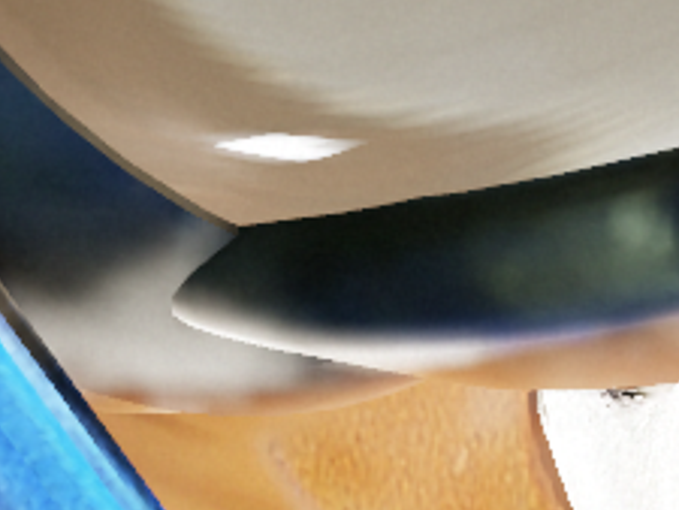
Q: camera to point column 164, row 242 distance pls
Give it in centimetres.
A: 36.7 cm.
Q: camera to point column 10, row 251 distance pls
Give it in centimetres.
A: 36.9 cm.
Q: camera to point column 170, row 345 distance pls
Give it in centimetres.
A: 38.1 cm.
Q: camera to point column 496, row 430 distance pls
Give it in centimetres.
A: 45.4 cm.
